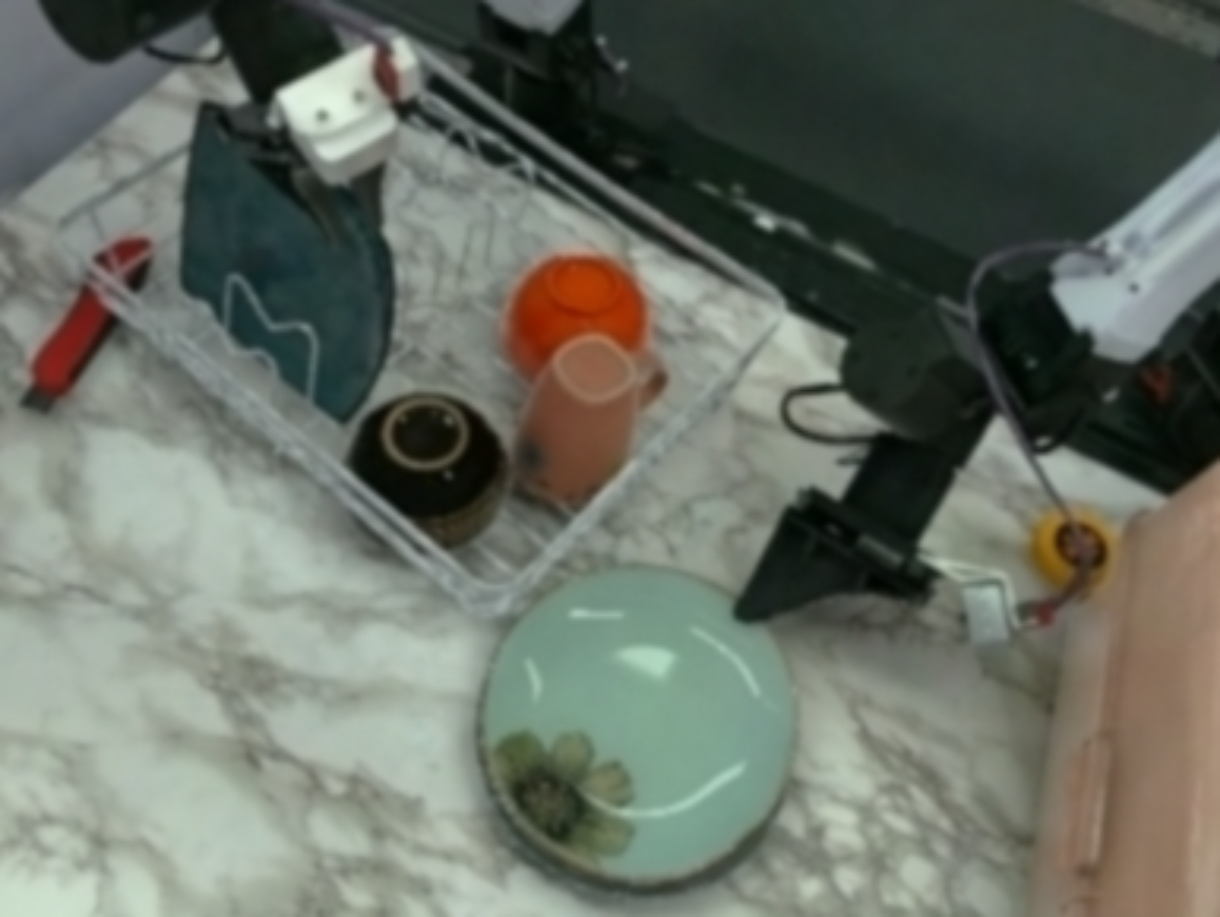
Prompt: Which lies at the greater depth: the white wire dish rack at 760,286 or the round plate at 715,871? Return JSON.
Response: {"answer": "white wire dish rack"}

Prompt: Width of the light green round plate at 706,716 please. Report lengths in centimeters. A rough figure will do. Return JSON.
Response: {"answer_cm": 20}

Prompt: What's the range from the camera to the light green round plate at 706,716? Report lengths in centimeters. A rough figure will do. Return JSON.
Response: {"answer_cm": 84}

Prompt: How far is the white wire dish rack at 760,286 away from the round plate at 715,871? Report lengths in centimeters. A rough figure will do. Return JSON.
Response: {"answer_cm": 38}

